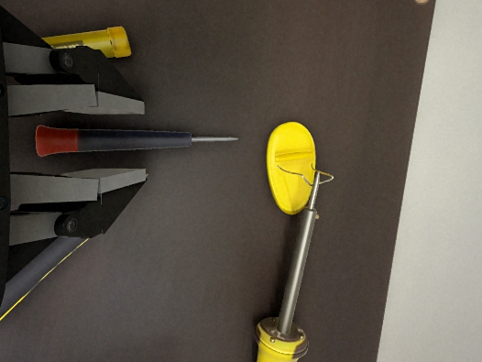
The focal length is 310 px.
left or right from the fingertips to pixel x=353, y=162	Right
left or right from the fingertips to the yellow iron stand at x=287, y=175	Right
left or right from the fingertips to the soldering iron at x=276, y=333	Right
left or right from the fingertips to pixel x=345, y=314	Right
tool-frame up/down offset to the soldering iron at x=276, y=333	Down: 13cm
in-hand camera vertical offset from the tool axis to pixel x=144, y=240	Down: 6cm
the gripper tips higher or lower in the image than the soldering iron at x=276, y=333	Higher
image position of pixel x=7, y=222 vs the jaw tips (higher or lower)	Lower
